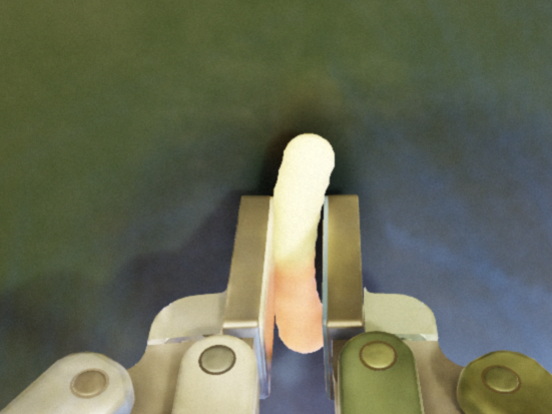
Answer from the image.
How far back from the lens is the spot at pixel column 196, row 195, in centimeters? 16.0
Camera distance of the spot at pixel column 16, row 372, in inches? 7.8
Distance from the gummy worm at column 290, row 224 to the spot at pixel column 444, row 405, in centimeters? 4.8
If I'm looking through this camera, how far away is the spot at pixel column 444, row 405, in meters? 0.112
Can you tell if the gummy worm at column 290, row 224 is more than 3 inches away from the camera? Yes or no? Yes.
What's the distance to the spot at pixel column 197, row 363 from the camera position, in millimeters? 114
